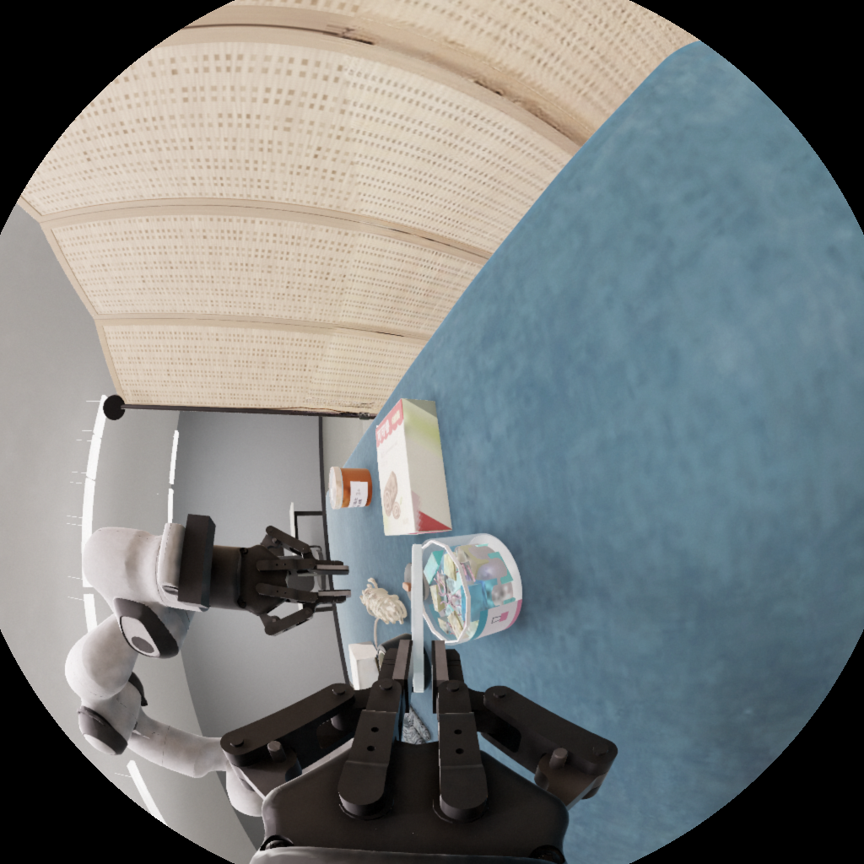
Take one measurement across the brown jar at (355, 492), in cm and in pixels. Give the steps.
Actual span ≈ 7.5 cm
Endpoints: (355, 468), (356, 506)
Apparent span = √((356 − 355)² + (506 − 468)²) = 38 px
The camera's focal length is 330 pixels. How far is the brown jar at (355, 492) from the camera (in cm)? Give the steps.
Distance from the camera = focal length × actual span / apparent span = 330 × 7.5 / 38 = 65.1 cm
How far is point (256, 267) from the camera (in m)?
0.73
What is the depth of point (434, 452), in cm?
37.2
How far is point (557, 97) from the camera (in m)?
0.26
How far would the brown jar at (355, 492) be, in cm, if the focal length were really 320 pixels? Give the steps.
Distance from the camera = focal length × actual span / apparent span = 320 × 7.5 / 38 = 63.2 cm
